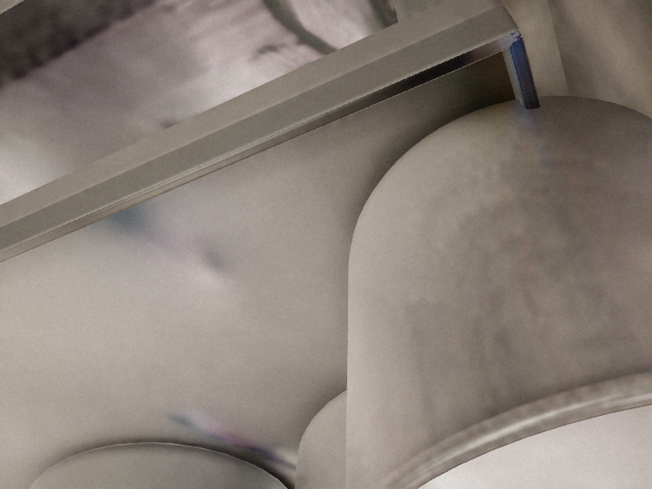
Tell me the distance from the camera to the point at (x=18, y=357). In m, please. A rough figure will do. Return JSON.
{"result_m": 0.23}
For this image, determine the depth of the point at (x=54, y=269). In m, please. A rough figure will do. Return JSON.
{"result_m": 0.20}
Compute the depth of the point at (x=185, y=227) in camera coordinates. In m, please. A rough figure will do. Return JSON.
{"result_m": 0.19}
